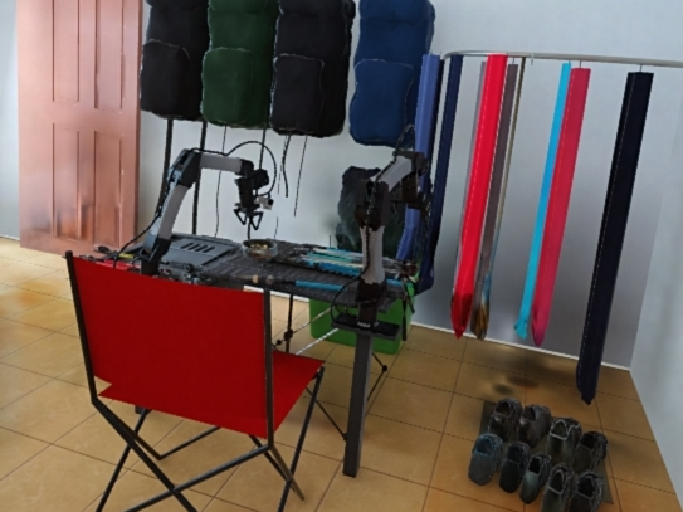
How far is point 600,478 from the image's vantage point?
72.63 inches

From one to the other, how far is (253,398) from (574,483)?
1.231 m

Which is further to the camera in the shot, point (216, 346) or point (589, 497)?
point (589, 497)

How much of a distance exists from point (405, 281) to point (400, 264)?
110 mm

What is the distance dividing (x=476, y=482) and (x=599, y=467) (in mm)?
491

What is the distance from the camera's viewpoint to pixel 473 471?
73.54 inches

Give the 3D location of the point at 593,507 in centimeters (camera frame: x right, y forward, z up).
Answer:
(77.1, 172.5, -76.2)

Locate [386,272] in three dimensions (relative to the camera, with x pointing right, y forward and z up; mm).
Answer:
(180, 2150, -63)

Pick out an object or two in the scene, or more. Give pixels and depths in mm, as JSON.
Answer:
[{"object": "red camping chair", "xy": [210, 336], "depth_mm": 1245}]

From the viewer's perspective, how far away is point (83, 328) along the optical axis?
138.5 cm

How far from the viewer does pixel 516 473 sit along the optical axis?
5.991ft

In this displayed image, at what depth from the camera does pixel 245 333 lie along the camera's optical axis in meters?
1.227

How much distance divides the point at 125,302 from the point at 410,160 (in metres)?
0.895

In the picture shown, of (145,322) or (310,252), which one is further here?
(310,252)

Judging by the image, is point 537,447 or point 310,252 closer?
point 537,447

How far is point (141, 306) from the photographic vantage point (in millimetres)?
1258

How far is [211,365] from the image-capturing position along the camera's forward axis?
128.6 centimetres

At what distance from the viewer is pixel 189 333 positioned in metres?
1.255
